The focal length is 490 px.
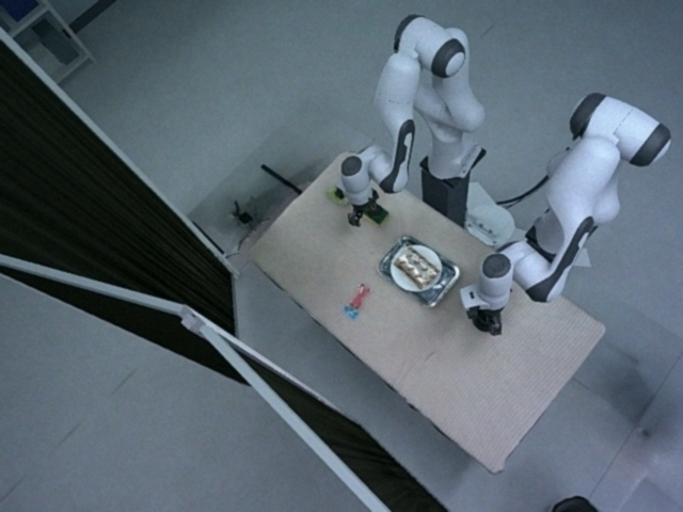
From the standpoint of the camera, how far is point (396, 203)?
6.319ft

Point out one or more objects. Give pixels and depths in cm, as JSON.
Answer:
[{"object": "gold packet", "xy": [412, 261], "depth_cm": 177.1}, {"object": "metal tray", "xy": [447, 276], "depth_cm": 176.4}, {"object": "candy packet", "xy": [352, 312], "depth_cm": 177.1}, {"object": "folding screen", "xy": [131, 240], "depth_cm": 168.5}]

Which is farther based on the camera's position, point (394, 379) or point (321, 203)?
point (321, 203)

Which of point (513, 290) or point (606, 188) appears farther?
point (513, 290)

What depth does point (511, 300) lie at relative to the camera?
1.691 meters

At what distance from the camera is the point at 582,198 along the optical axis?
111.2 cm

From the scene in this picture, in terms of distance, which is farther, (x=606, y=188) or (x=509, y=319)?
(x=509, y=319)

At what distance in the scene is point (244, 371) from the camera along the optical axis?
705mm

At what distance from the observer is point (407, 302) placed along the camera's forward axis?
1755mm

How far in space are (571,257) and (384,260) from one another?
2.476 ft

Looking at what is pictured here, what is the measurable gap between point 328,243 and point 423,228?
0.372m

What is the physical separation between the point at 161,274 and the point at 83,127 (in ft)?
1.917

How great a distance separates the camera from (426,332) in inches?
66.88

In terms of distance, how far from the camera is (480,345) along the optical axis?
1.649 m

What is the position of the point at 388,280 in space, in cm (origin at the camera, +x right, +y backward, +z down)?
(17.4, -178.1, 8.8)

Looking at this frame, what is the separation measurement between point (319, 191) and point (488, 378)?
3.192 ft

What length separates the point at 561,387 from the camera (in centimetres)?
155.1

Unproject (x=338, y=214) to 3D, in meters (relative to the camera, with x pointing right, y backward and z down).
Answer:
(-0.011, -1.951, -0.165)
